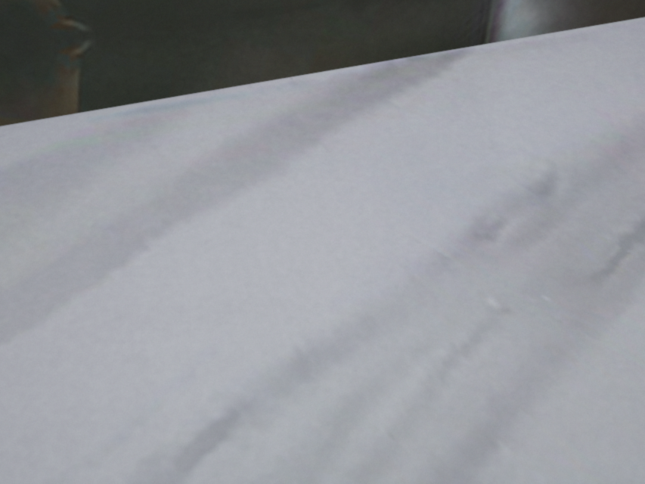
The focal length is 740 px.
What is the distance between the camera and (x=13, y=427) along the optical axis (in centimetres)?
23.3

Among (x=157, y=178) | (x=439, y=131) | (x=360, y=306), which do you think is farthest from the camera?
(x=439, y=131)

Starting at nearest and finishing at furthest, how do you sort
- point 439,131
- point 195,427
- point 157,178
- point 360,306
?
1. point 195,427
2. point 360,306
3. point 157,178
4. point 439,131

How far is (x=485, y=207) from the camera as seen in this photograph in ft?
0.995

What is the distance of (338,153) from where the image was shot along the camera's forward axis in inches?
12.77

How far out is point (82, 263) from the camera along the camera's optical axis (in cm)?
27.9

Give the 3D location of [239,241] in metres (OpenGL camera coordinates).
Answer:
(-0.033, 0.000, -0.288)

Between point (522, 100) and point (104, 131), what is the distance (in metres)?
0.196

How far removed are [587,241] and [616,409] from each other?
7.5cm

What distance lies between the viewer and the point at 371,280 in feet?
0.905

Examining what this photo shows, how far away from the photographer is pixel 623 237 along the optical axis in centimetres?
29.3

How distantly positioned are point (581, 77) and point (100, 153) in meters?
0.234

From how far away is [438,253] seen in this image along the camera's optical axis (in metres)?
0.286

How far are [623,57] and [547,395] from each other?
21.3 centimetres

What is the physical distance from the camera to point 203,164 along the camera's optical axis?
31.8cm

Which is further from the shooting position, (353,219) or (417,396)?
(353,219)

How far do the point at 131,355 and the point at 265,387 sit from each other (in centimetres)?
4.8

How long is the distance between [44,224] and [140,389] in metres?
0.090

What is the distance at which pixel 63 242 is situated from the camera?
11.28 inches

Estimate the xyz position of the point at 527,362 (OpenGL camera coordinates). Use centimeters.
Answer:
(7.0, -4.1, -25.3)

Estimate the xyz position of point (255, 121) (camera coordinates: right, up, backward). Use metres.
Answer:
(-0.031, 0.055, -0.339)

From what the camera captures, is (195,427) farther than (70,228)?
No

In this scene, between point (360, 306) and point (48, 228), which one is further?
point (48, 228)
